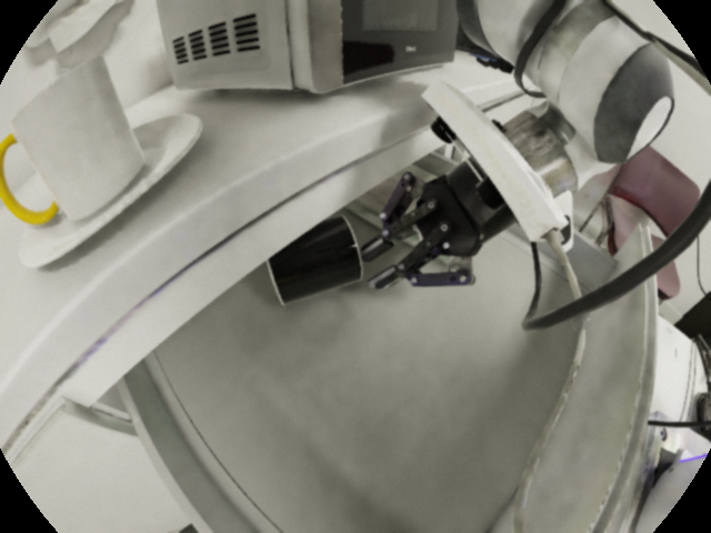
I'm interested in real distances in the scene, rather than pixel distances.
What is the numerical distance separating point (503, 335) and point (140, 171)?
0.401m

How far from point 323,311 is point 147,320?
0.194 m

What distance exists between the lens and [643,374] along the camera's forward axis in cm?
12.6

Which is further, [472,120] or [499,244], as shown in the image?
[499,244]

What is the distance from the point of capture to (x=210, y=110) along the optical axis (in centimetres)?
24.7

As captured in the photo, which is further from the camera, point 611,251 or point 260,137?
point 611,251

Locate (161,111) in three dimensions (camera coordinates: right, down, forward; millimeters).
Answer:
(-284, -227, 288)

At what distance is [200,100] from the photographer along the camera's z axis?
288mm

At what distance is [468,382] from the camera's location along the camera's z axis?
25.9cm

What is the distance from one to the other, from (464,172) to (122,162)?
0.869 feet

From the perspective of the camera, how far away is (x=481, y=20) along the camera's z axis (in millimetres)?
128

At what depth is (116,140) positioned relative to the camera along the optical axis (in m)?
0.120

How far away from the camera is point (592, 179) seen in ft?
3.508

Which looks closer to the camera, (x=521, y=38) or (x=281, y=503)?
(x=521, y=38)

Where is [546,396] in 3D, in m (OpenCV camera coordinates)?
(0.218, 0.150, 0.238)

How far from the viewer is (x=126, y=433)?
0.168 m

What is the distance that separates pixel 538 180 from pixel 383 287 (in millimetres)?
187
